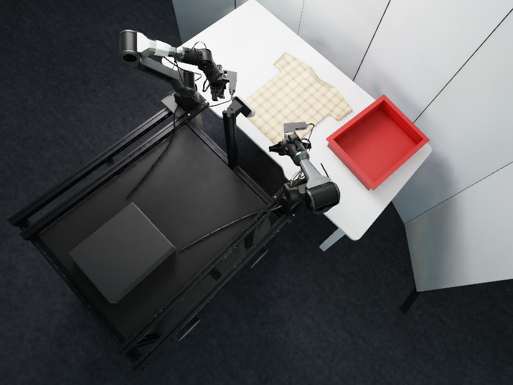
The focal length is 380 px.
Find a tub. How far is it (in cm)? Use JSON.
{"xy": [375, 141], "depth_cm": 173.7}
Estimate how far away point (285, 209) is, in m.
1.499
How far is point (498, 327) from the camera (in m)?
2.230
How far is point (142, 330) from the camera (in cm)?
126.9
